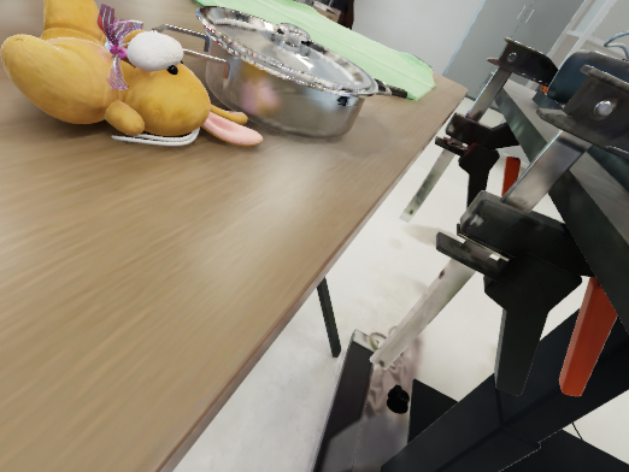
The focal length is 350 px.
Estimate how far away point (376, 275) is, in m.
1.23
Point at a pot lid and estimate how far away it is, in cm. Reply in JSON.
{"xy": [313, 65], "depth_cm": 17.9}
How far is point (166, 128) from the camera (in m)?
0.13
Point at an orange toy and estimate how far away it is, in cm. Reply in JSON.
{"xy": [122, 95], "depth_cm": 12.8}
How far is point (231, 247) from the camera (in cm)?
10.6
